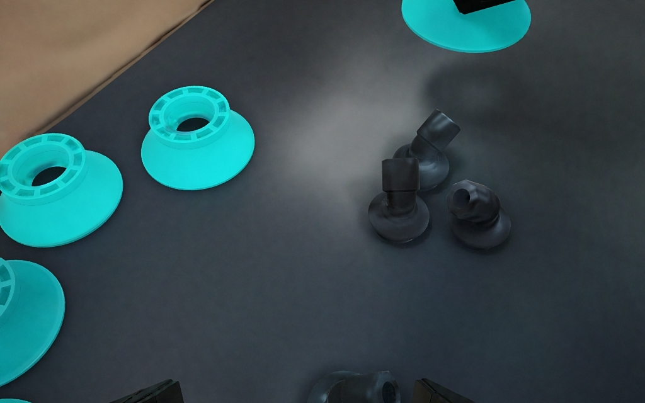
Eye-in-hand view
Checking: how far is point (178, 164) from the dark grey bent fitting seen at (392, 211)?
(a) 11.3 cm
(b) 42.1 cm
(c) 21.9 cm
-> a
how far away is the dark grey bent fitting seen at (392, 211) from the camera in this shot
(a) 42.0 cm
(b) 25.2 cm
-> b
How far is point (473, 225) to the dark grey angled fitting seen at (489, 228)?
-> 0.7 cm.
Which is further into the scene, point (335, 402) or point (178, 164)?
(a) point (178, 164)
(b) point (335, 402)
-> a
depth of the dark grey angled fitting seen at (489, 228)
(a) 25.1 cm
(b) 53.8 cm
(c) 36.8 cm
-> a
